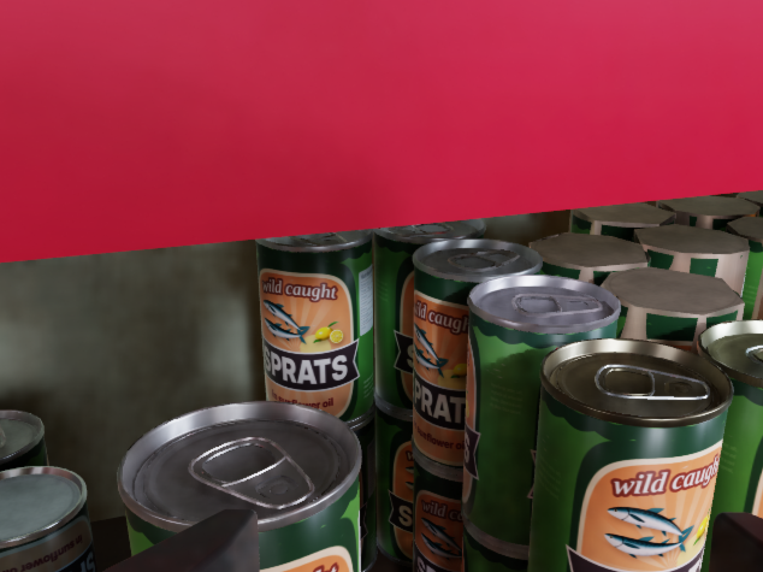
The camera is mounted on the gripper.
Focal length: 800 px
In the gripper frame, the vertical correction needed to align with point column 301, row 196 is 4.6 centimetres up.
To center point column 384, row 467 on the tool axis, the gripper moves 2.9 centimetres left and 11.0 centimetres down.
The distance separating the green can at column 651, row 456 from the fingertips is 11.2 centimetres.
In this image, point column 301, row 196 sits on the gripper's left.
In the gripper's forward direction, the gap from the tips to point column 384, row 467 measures 28.2 centimetres.
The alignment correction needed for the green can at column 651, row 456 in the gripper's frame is 5.1 centimetres right and 2.7 centimetres down.
